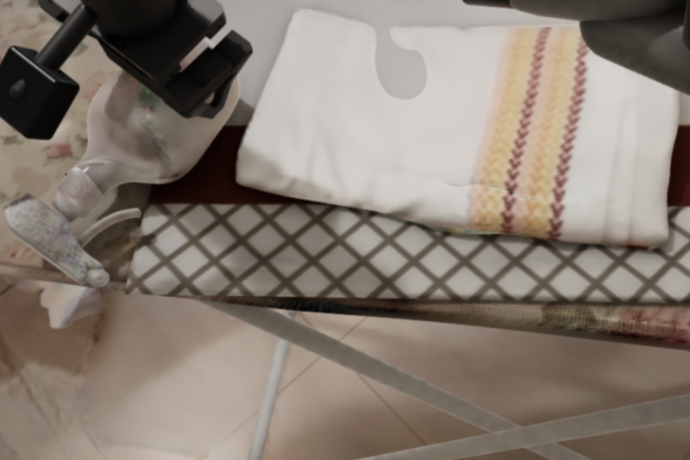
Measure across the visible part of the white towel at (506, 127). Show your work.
Actual size ≈ 33.2 cm
Edge pixels: (256, 105), (674, 143)
Apparent size = √((674 - 256)² + (143 - 105)²) = 420 px
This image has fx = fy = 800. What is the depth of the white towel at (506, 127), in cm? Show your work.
Depth = focal length × actual size / apparent size = 800 × 33.2 / 420 = 63.2 cm
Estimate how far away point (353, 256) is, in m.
0.602
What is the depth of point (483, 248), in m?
0.599
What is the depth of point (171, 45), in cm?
50.1
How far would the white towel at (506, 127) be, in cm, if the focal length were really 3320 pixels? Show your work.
Depth = focal length × actual size / apparent size = 3320 × 33.2 / 420 = 262.4 cm
